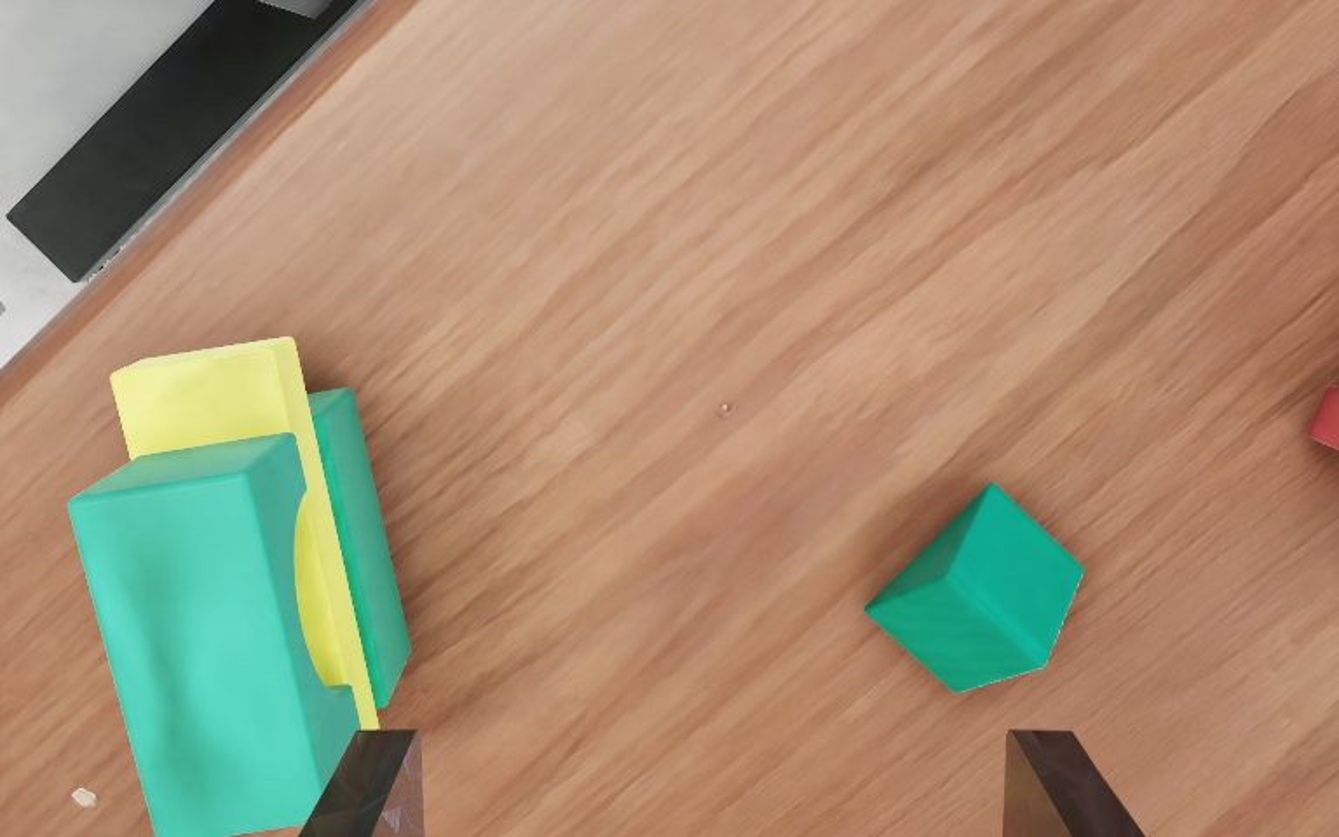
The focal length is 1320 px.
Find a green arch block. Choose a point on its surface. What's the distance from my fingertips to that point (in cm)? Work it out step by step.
Where the fingertips would meet: at (709, 779), depth ≈ 16.1 cm
Green arch block: at (236, 740), depth ≈ 21.2 cm
Ahead = object depth - fingertip depth = 21.2 - 16.1 = 5.1 cm
Right of the fingertips ≈ -7.4 cm
Down from the fingertips ≈ 0.8 cm
Distance = sqrt(ahead^2 + right^2 + down^2) = sqrt(5.1^2 + (-7.4)^2 + 0.8^2) = 9.0 cm
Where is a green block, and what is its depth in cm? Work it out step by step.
Location: (959, 616)
Opposite edges: (925, 666), (1050, 535)
Apparent span = sqrt((1050 - 925)^2 + (666 - 535)^2) = 181 px
Physical span ≈ 3.9 cm
Depth = focal length * physical span / apparent span = 1320 * 3.9 / 181 = 28.4 cm
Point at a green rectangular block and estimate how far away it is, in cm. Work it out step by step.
Location: (382, 637)
Opposite edges: (329, 390), (394, 686)
Apparent span = sqrt((394 - 329)^2 + (686 - 390)^2) = 303 px
Physical span ≈ 6.1 cm
Depth = focal length * physical span / apparent span = 1320 * 6.1 / 303 = 26.6 cm
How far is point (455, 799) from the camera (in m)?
0.30
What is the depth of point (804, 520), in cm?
28.4
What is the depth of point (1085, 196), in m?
0.27
